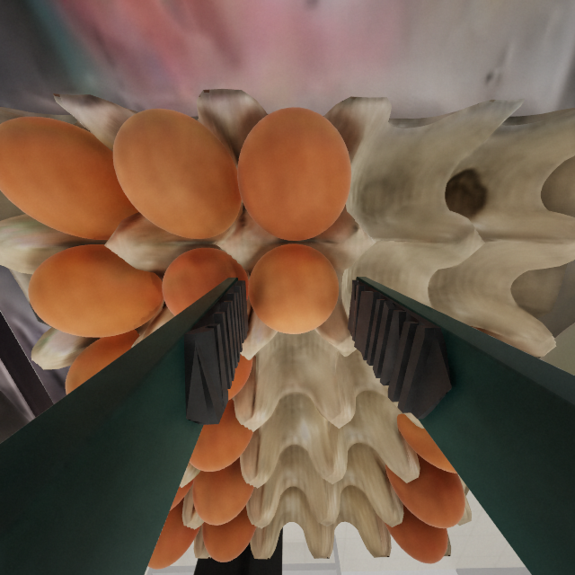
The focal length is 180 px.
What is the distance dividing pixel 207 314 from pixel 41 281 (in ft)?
0.261

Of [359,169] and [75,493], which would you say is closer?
[75,493]

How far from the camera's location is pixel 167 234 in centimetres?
8.9

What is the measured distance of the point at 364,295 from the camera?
2.46 inches

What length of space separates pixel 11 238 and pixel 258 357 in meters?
0.120

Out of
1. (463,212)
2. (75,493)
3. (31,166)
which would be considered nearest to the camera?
(75,493)

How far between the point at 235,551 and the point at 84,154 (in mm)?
246

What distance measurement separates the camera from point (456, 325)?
3.8cm

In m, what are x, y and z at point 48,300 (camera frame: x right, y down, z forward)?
(-0.090, 0.005, 0.069)

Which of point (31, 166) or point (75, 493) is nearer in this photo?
point (75, 493)

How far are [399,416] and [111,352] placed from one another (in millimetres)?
178

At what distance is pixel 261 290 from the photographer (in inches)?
2.98

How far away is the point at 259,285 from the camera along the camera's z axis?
0.077 m

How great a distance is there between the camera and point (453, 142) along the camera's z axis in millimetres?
79

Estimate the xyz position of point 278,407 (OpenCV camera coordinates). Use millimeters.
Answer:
(-8, 97, 148)

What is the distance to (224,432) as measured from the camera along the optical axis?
0.104 metres

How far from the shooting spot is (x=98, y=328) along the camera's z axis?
0.079 meters

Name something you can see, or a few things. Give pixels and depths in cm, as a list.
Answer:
- brown egg (308, 289): 7.2 cm
